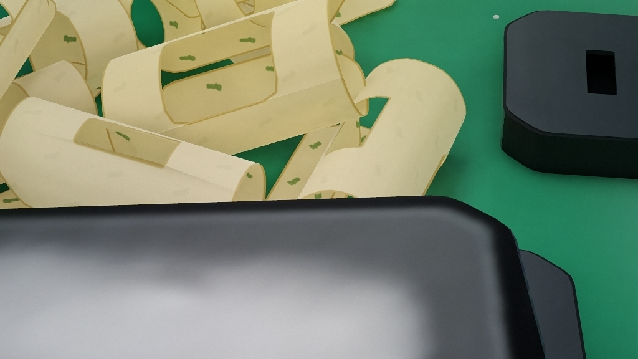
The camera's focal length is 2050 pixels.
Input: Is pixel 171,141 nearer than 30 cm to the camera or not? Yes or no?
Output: No.
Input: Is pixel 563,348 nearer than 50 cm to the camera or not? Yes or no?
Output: No.
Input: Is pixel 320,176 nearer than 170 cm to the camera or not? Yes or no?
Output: Yes.
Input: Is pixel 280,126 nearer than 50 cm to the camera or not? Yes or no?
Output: No.
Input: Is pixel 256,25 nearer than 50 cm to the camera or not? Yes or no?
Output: No.
